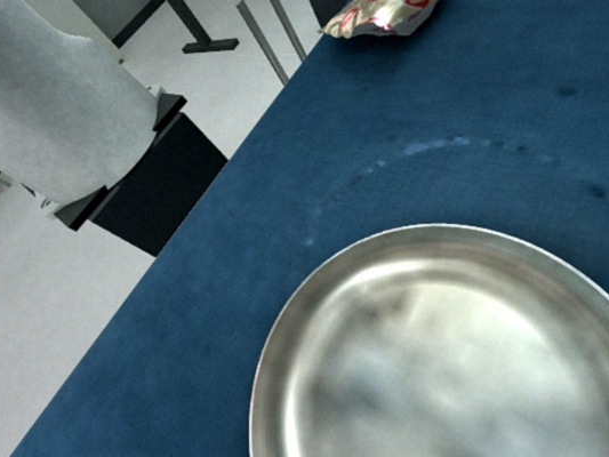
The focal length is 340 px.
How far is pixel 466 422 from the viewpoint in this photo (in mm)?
117

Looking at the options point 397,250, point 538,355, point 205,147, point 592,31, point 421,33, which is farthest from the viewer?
point 205,147

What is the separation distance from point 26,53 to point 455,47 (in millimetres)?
320

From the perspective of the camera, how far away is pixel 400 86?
22.5 centimetres

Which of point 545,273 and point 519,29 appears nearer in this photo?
point 545,273

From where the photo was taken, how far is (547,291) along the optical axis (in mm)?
122

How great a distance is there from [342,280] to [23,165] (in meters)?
0.317

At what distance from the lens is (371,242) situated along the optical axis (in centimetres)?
15.5

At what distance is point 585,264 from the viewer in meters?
0.126

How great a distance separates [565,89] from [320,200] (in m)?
0.140

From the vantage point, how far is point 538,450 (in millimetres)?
105

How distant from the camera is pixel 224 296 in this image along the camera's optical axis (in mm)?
201

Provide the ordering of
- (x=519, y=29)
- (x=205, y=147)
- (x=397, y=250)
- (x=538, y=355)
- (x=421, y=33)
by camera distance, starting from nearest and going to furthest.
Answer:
(x=538, y=355), (x=397, y=250), (x=519, y=29), (x=421, y=33), (x=205, y=147)

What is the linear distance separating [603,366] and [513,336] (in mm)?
26

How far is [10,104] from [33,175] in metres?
0.067

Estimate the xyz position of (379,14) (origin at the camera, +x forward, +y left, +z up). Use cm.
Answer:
(21.8, -4.9, 13.9)

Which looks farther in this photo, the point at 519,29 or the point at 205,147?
the point at 205,147

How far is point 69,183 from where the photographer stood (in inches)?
13.00

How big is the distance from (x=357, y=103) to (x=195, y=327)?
7.07 inches

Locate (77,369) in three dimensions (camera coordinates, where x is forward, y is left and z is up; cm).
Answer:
(22.7, 14.7, -9.1)

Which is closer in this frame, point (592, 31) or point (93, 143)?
point (592, 31)

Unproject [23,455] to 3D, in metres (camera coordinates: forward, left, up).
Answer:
(0.210, 0.167, -0.135)

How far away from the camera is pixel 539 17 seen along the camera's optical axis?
200 millimetres
